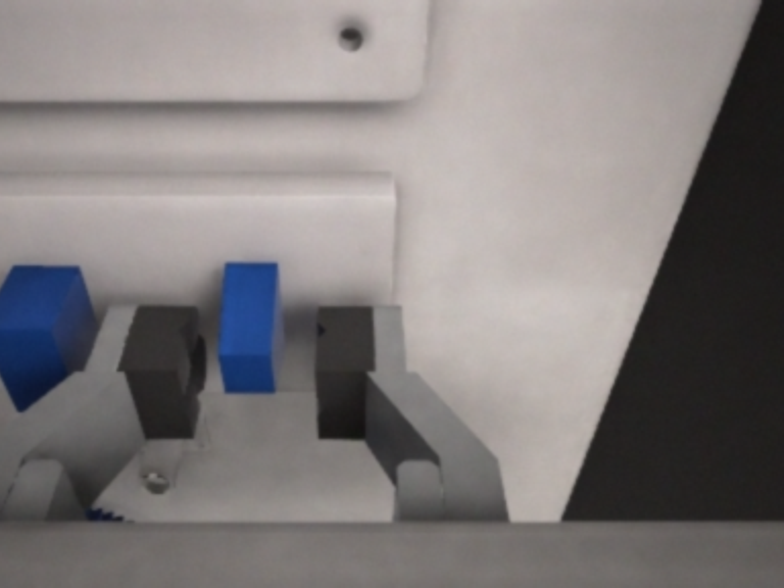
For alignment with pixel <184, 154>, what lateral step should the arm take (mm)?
12 mm left
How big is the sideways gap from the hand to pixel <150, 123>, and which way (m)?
0.016 m left
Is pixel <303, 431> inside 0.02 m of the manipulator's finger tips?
No
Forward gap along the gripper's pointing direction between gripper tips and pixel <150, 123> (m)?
Approx. 0.011 m
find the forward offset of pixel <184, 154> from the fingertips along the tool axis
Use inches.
Approx. 0.4 in
